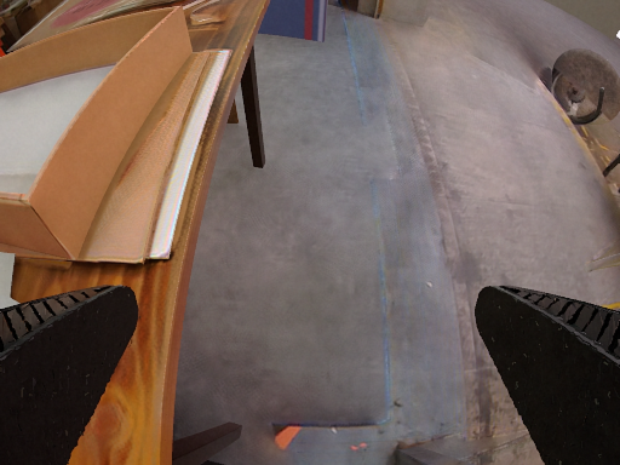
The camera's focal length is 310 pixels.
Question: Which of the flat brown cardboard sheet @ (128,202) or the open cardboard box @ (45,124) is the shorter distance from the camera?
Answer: The flat brown cardboard sheet.

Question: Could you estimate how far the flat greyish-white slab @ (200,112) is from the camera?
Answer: 24.2 cm.

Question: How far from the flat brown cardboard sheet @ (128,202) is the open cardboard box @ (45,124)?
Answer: 19.7 cm.

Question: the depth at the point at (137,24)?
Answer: 25.7 cm.

